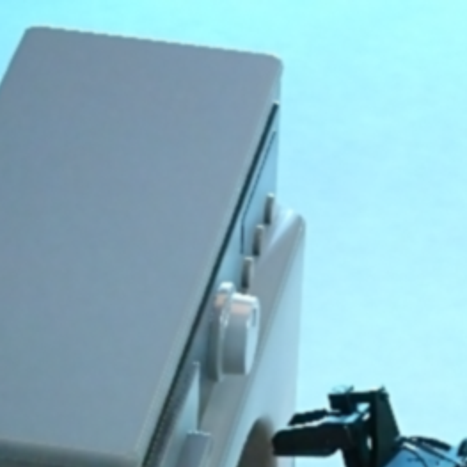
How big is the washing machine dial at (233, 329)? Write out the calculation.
True span ≈ 4.0 cm
Endpoints: (228, 374), (238, 294)
Apparent span = √((238 - 228)² + (374 - 294)²) = 81 px
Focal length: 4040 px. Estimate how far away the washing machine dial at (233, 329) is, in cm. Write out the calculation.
Distance from the camera = focal length · true span / apparent span = 4040 · 4.0 / 81 = 199.5 cm
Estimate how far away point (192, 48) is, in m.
2.151
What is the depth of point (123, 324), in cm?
193.0
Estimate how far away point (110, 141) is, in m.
2.070
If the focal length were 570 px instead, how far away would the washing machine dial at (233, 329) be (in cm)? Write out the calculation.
Distance from the camera = focal length · true span / apparent span = 570 · 4.0 / 81 = 28.1 cm
